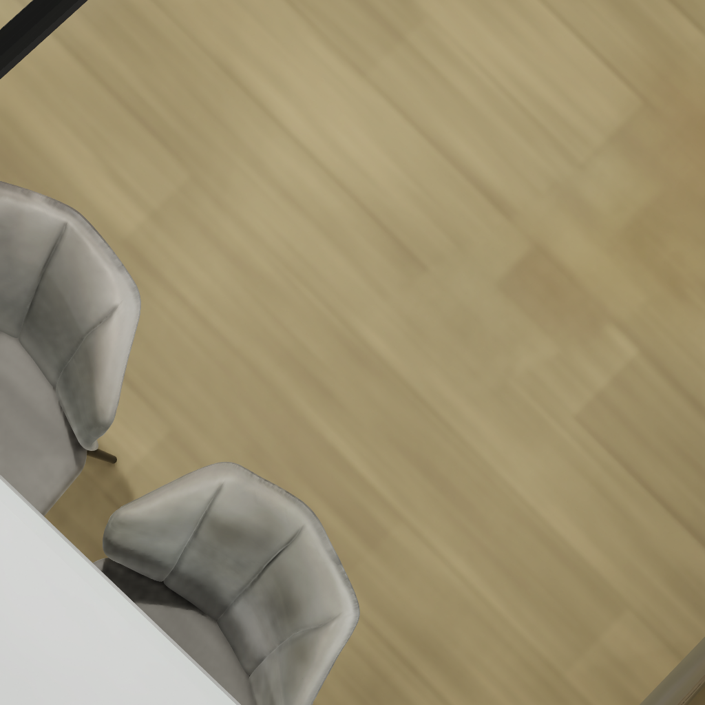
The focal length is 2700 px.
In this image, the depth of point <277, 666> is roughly 14.5 feet.
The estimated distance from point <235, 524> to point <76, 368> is 1.3 feet.
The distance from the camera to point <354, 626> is 14.0 feet.
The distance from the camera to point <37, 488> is 15.3 feet.
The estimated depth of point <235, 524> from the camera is 14.2 feet.
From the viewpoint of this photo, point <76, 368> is 14.7 feet away.
